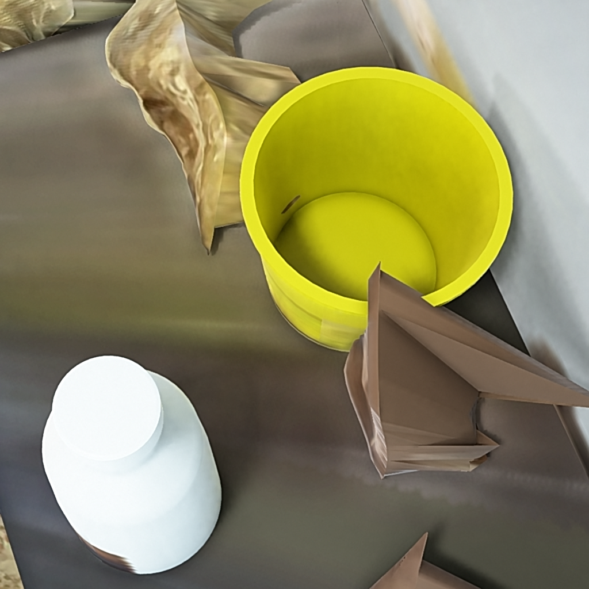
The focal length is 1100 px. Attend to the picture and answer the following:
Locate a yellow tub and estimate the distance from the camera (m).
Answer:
[413, 169], 0.525 m

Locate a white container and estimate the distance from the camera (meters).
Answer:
(103, 457), 0.341 meters

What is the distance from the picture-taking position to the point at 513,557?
1.650 ft

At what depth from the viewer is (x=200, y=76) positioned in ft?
1.73

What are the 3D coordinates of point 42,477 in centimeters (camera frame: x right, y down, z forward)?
(-11.6, 8.4, 50.5)

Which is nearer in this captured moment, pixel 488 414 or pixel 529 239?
pixel 529 239

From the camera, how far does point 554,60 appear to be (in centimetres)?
41.2

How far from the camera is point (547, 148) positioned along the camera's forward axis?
0.44m

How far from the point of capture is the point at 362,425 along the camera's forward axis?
0.50 metres

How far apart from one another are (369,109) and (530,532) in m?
0.21

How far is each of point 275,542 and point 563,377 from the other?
0.496ft

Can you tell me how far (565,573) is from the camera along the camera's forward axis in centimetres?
50.2

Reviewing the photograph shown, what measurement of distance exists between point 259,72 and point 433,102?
0.349 ft

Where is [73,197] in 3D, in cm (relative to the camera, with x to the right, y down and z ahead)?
(-11.1, -4.9, 55.4)

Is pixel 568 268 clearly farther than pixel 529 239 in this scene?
No

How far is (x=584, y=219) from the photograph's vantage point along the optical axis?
1.415ft

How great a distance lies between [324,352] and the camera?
1.746 feet

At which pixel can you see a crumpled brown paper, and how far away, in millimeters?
(410, 343), 448 millimeters

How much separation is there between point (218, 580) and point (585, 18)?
28.5cm

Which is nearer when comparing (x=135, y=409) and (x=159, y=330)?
(x=135, y=409)
